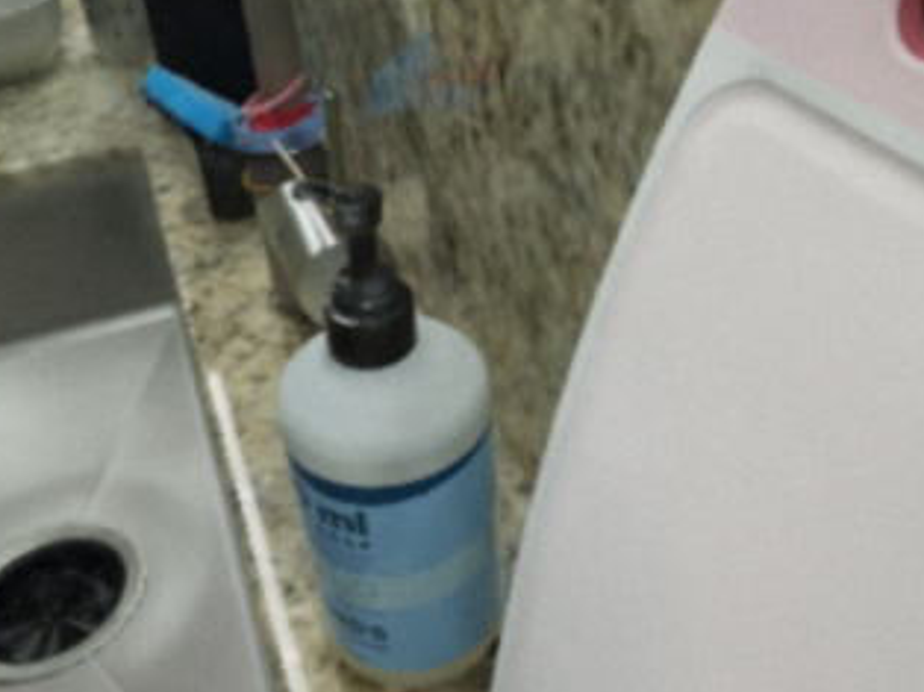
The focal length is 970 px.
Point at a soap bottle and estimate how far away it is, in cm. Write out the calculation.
Location: (389, 581)
Edge pixels: (300, 520), (496, 488)
Size in pixels = √((496 - 300)² + (520 - 488)²) = 199 px
Real size ≈ 6.2 cm
Depth = focal length · real size / size in pixels = 970 · 6.2 / 199 = 30.2 cm
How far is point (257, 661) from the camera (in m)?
0.524
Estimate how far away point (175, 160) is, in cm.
69.8
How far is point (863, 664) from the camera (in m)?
0.139
